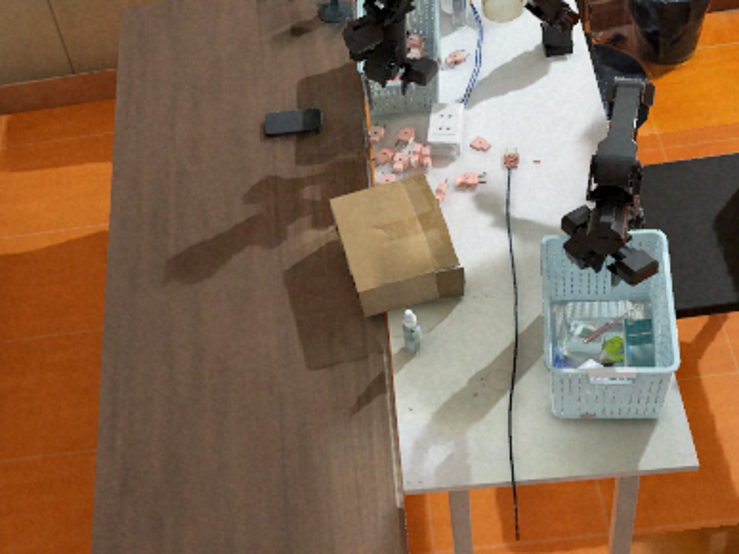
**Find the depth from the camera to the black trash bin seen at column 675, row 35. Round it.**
3.8 meters

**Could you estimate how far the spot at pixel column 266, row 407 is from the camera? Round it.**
2.4 meters

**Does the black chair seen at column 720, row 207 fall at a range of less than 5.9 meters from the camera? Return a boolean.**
true

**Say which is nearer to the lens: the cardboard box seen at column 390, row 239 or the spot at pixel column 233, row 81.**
the cardboard box seen at column 390, row 239

